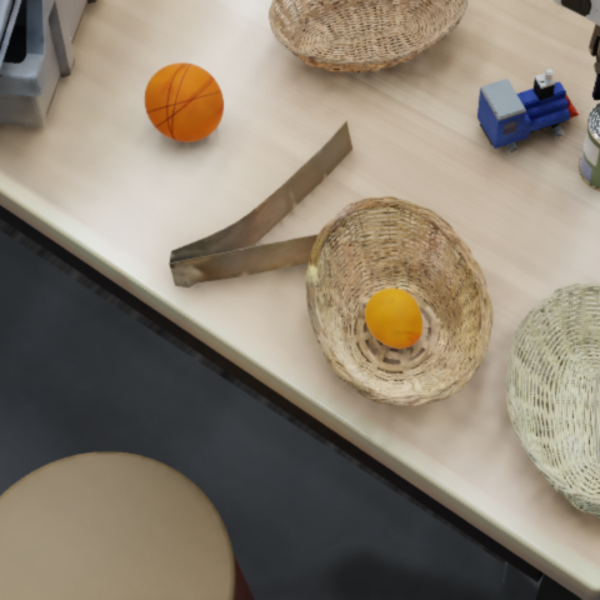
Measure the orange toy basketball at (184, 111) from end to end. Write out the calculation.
Actual span ≈ 8.6 cm
Opposite edges: (184, 62), (184, 141)
Apparent span = 141 - 62 = 79 px
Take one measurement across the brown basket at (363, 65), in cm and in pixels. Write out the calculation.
Actual span ≈ 19.3 cm
Opposite edges: (275, 36), (447, 36)
Apparent span = 447 - 275 = 172 px
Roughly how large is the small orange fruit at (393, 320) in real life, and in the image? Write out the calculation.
Actual span ≈ 5.9 cm
Opposite edges: (393, 287), (393, 347)
Apparent span = 347 - 287 = 60 px
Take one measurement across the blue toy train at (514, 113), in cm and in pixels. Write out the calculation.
Actual span ≈ 9.8 cm
Opposite edges: (480, 124), (567, 96)
Apparent span = sqrt((567 - 480)^2 + (124 - 96)^2) = 91 px
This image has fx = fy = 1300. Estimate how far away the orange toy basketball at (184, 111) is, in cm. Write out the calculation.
Distance from the camera = focal length * actual span / apparent span = 1300 * 8.6 / 79 = 141.5 cm
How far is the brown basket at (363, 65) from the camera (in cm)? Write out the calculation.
Distance from the camera = focal length * actual span / apparent span = 1300 * 19.3 / 172 = 145.9 cm
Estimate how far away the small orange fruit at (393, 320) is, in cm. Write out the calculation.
Distance from the camera = focal length * actual span / apparent span = 1300 * 5.9 / 60 = 127.8 cm
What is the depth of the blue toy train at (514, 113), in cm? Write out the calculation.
Distance from the camera = focal length * actual span / apparent span = 1300 * 9.8 / 91 = 140.0 cm
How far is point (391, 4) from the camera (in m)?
1.549
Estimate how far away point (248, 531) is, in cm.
228.4
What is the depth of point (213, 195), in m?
1.430
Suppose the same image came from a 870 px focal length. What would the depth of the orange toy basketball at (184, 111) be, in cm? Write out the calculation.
Distance from the camera = focal length * actual span / apparent span = 870 * 8.6 / 79 = 94.7 cm
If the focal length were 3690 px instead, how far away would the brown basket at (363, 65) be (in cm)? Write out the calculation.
Distance from the camera = focal length * actual span / apparent span = 3690 * 19.3 / 172 = 414.1 cm
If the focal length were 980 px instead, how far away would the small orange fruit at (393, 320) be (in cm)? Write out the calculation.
Distance from the camera = focal length * actual span / apparent span = 980 * 5.9 / 60 = 96.4 cm
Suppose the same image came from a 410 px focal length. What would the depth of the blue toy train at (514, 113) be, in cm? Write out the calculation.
Distance from the camera = focal length * actual span / apparent span = 410 * 9.8 / 91 = 44.2 cm
